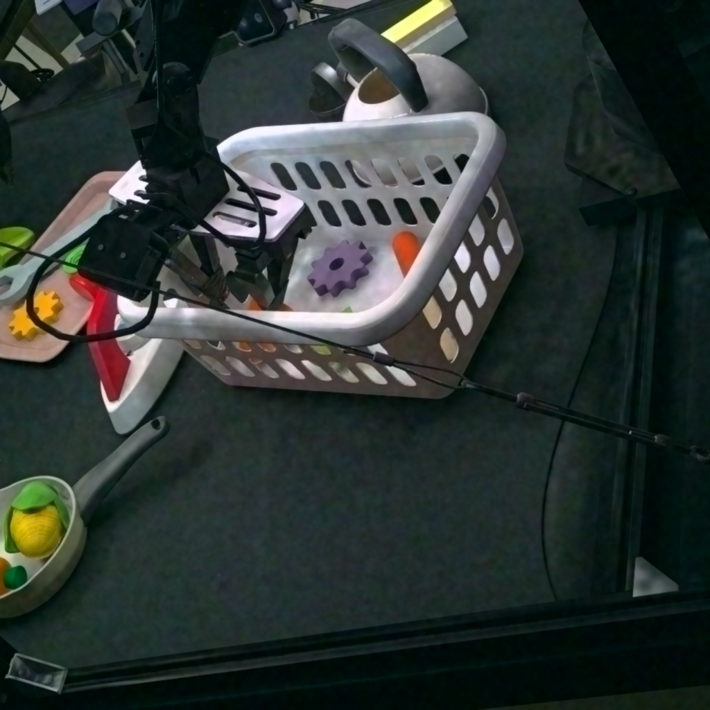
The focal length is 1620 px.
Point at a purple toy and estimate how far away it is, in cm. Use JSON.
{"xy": [347, 271], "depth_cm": 125.0}
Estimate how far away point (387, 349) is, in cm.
108.0
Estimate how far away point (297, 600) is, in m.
1.07
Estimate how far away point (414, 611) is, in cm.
101.0
